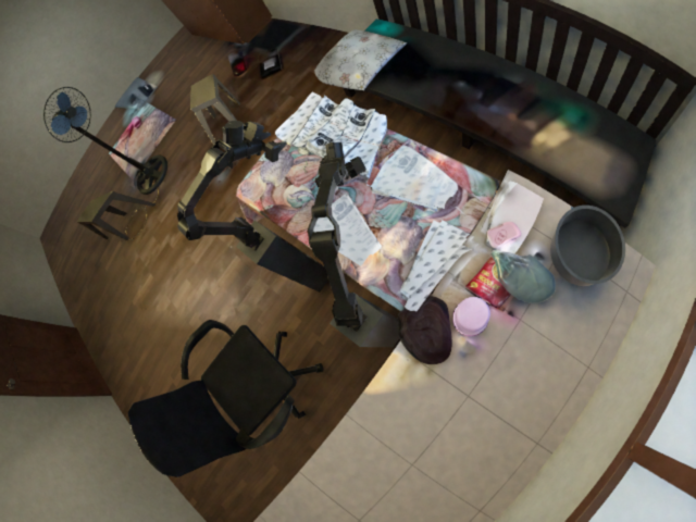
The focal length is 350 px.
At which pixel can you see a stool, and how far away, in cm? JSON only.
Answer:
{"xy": [204, 96], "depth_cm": 222.3}

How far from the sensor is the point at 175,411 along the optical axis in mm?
1369

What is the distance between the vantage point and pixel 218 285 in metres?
2.279

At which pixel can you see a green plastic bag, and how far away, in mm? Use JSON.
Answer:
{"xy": [532, 273], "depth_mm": 990}

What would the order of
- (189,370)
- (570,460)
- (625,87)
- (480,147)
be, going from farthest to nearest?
(189,370), (480,147), (625,87), (570,460)

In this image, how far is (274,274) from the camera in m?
2.168

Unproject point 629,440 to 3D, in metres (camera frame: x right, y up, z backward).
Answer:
(0.604, -0.387, -0.504)

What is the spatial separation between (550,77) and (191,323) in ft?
9.294

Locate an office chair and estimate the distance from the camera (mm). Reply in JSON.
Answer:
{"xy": [198, 432], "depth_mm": 1366}

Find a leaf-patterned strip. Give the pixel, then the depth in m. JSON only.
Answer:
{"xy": [417, 300], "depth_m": 1.132}

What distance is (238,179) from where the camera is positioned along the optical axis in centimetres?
245.3

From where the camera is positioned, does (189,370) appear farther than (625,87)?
Yes

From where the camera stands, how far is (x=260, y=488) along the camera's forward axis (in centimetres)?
184.3

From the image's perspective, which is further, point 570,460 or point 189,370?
point 189,370

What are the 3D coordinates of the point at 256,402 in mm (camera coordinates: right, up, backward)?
(-441, -680, -1537)

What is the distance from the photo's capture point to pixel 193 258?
94.73 inches

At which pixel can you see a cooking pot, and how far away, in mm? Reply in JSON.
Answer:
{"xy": [581, 237], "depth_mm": 1026}

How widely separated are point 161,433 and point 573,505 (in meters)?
1.509

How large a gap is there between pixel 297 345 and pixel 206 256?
97.0 centimetres

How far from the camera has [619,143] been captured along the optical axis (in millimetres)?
1400

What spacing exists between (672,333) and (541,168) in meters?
1.115

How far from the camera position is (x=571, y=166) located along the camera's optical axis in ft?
4.795
